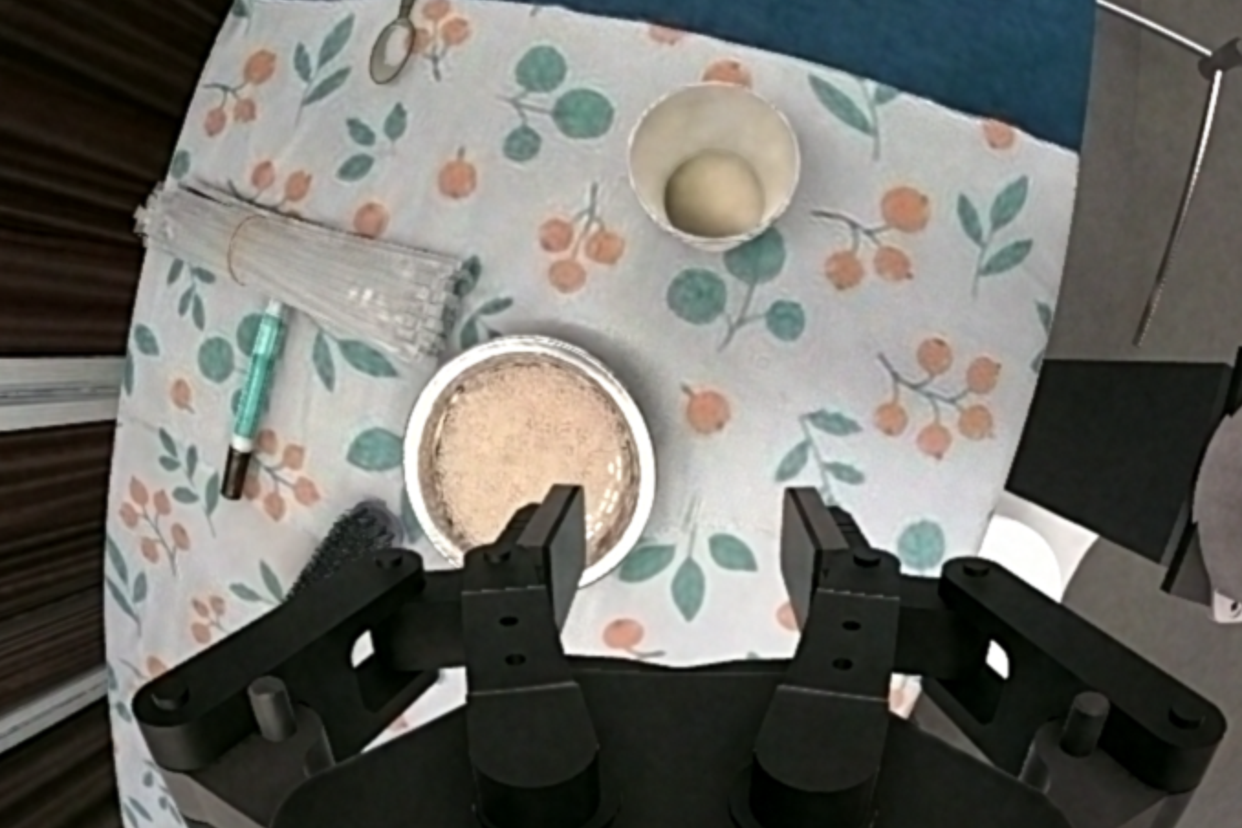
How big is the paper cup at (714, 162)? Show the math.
Actual size ≈ 7.3 cm
Endpoints: (626, 162), (800, 162)
Size in the image = 800 - 626 = 174 px
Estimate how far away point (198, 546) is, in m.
0.382
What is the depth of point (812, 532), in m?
0.122
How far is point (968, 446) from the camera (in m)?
0.342
